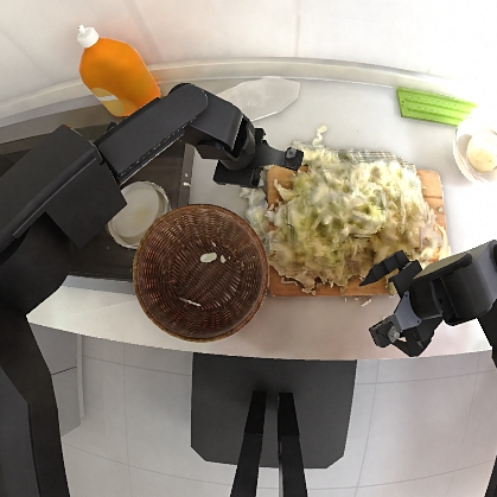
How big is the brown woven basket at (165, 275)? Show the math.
Physical size ~ 22.7 cm
Edges: (201, 204), (201, 342)
Apparent size = 342 - 204 = 138 px
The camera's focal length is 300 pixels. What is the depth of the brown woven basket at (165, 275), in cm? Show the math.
Distance from the camera = focal length * physical size / apparent size = 300 * 22.7 / 138 = 49.3 cm
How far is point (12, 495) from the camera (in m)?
0.124
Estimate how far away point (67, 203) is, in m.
0.254
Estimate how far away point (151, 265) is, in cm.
53.4
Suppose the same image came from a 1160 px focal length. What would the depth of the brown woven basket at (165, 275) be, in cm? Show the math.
Distance from the camera = focal length * physical size / apparent size = 1160 * 22.7 / 138 = 190.8 cm
